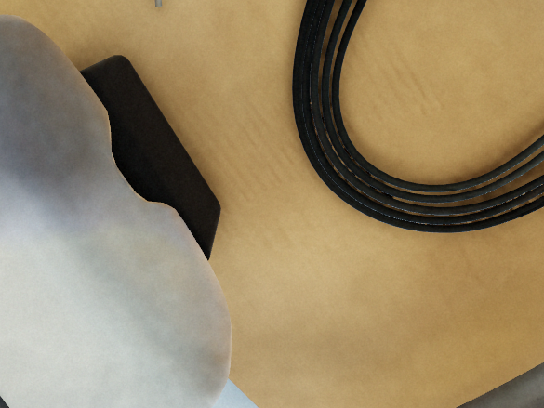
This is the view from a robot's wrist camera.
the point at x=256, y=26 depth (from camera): 24 cm
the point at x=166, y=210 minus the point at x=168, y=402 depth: 5 cm
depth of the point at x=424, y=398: 36 cm
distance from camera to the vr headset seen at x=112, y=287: 14 cm
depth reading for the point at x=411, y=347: 33 cm
